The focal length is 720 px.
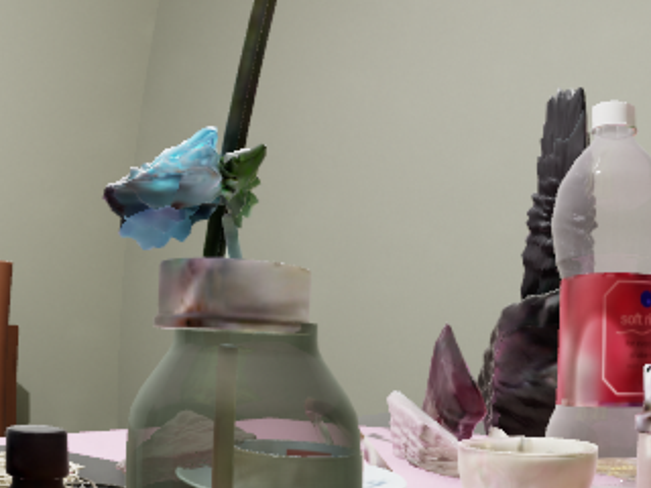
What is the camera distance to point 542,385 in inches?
24.26

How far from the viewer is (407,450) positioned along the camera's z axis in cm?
61.8

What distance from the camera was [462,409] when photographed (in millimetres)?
615

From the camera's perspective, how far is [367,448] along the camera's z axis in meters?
0.511

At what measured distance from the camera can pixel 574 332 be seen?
447mm

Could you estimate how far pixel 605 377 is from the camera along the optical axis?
42.6cm

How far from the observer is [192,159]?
12.4cm
